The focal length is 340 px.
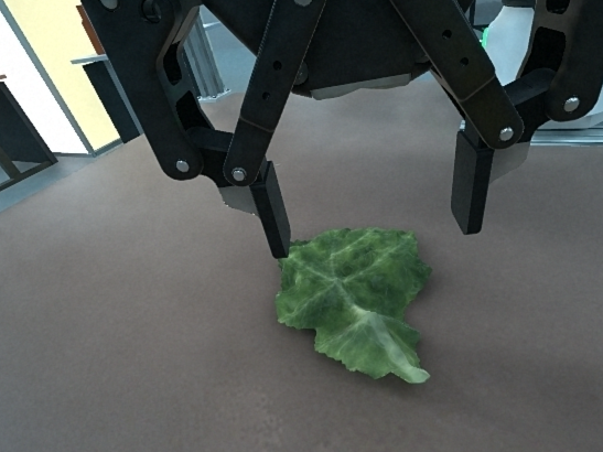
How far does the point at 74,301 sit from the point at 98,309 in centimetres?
3.4

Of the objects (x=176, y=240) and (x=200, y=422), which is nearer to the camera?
(x=200, y=422)

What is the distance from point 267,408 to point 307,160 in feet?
1.08

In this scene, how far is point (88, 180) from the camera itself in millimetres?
556

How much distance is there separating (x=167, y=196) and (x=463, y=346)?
387mm

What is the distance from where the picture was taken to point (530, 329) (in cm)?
20.1

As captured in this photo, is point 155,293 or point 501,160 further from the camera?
point 155,293

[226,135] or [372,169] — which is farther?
[372,169]

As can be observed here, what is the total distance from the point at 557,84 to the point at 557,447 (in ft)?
0.53

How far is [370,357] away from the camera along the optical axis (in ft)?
0.59

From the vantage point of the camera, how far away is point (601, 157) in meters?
0.33

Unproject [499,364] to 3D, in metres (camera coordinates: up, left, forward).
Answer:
(-0.080, -0.114, 0.188)

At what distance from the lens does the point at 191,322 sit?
0.868ft

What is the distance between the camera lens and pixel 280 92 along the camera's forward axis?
0.331ft

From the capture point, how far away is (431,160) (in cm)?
39.5

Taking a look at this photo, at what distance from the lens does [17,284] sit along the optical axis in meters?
0.35

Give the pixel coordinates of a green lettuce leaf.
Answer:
(346, 264)

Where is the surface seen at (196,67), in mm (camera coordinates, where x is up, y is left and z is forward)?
(356, 234, 800)
